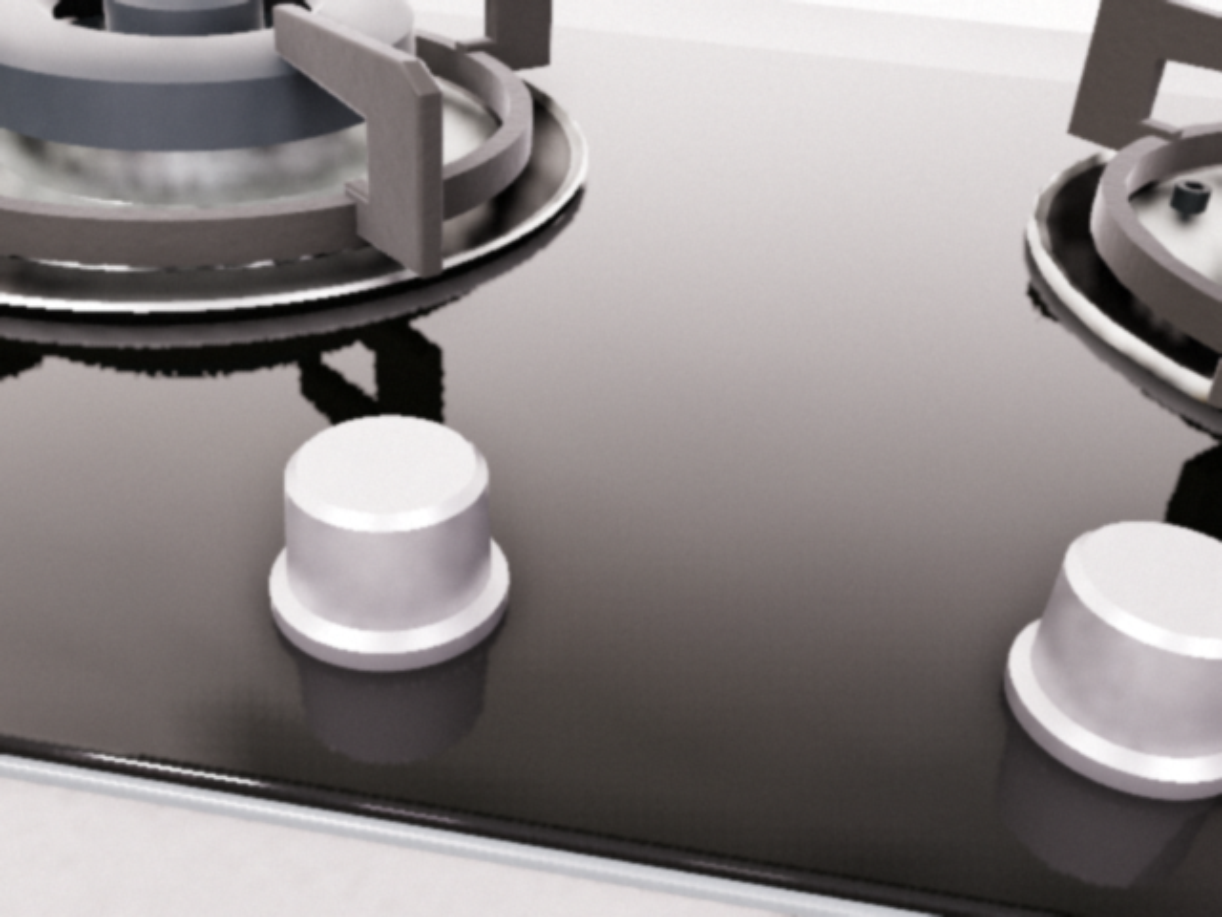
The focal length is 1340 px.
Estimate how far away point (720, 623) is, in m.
0.24
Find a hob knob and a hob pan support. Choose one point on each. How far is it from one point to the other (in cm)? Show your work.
Hob knob: pixel (388, 505), depth ~ 21.3 cm
Hob pan support: pixel (333, 52), depth ~ 32.0 cm
Offset across the image ~ 10.9 cm
Depth offset = 32.0 - 21.3 = 10.7 cm
Straight-line distance = sqrt(offset across the image**2 + depth offset**2) = sqrt(10.9**2 + 10.7**2) = 15.3 cm
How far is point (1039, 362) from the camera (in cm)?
32.6
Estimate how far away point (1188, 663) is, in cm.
19.8
